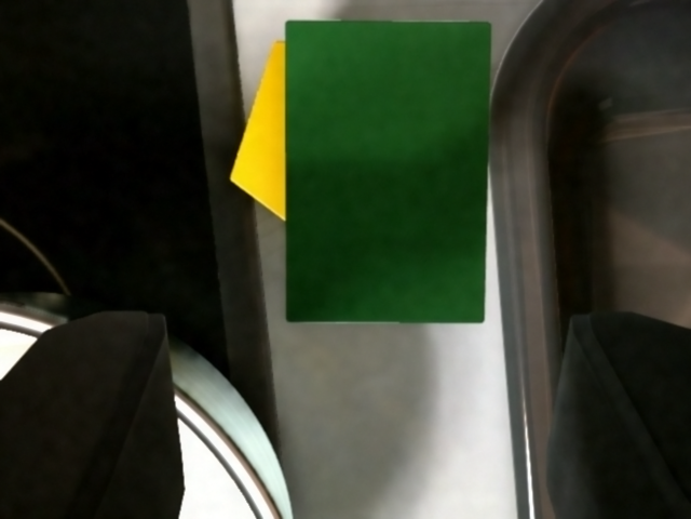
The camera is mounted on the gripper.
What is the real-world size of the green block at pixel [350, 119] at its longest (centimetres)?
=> About 3.8 centimeters
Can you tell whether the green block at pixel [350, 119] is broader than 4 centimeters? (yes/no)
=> No
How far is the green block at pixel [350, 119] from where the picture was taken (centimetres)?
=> About 10.2 centimeters
